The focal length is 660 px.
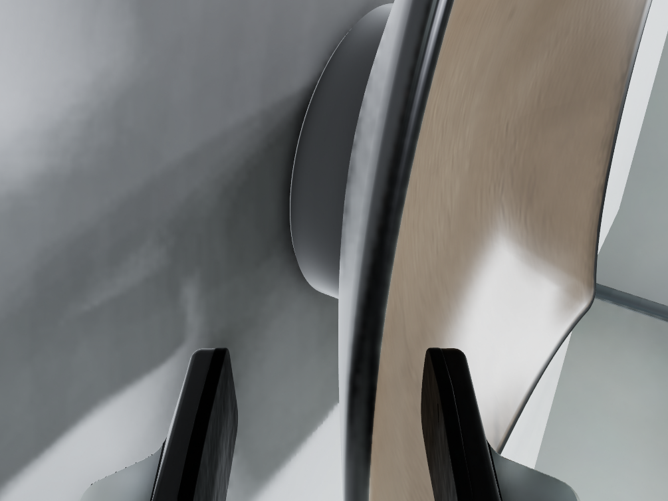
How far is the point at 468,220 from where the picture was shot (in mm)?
233

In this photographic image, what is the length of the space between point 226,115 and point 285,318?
70 mm

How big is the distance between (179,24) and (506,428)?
0.626 feet

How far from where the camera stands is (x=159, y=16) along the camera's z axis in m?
0.116

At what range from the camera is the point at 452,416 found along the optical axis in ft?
0.366

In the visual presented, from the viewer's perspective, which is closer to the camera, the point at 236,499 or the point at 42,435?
the point at 42,435

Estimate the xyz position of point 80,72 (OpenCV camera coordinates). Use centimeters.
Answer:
(-4.0, -2.8, 10.5)

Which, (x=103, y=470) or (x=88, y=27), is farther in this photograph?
(x=103, y=470)

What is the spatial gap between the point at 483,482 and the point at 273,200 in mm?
89

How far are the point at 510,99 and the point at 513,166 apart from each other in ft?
0.094

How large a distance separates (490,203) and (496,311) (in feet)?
0.140

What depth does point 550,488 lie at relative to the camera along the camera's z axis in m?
0.104

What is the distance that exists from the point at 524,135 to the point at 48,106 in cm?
17.8

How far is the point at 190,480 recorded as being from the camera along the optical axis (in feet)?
0.332

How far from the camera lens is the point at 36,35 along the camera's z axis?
97mm

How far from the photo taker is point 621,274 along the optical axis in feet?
5.701

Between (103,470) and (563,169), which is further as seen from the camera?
(563,169)

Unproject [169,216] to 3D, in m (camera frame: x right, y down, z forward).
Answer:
(-0.033, -0.007, 0.134)

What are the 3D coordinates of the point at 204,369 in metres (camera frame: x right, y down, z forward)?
(-0.024, 0.022, 0.122)

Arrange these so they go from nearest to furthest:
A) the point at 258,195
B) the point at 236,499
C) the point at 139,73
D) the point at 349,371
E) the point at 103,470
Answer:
the point at 349,371
the point at 139,73
the point at 103,470
the point at 258,195
the point at 236,499

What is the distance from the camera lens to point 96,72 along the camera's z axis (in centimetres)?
10.8

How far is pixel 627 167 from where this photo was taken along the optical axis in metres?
1.045

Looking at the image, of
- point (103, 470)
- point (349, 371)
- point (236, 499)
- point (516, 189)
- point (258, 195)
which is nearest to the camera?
point (349, 371)
